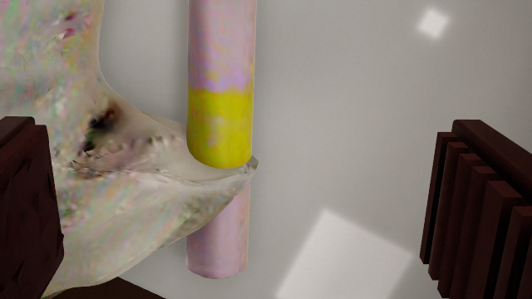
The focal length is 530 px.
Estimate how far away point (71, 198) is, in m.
0.228
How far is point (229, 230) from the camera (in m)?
0.250
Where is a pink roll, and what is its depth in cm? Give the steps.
Location: (214, 64)
Opposite edges: (187, 83), (254, 84)
Apparent span = sqrt((254 - 187)^2 + (84 - 83)^2) = 67 px
Physical span: about 3.1 cm
Depth = focal length * physical span / apparent span = 530 * 3.1 / 67 = 24.5 cm
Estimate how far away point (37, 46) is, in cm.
21.6
